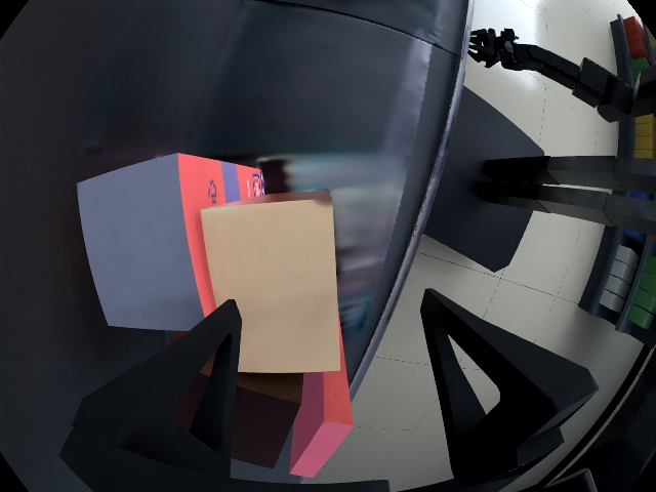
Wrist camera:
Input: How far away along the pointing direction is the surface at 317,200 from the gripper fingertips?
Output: About 0.043m.
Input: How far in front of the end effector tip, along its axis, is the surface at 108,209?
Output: About 0.036m.
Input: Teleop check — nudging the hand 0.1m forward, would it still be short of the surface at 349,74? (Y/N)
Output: Y.
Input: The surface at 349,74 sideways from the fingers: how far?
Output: Right by 0.035m.
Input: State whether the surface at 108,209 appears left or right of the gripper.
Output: Left.
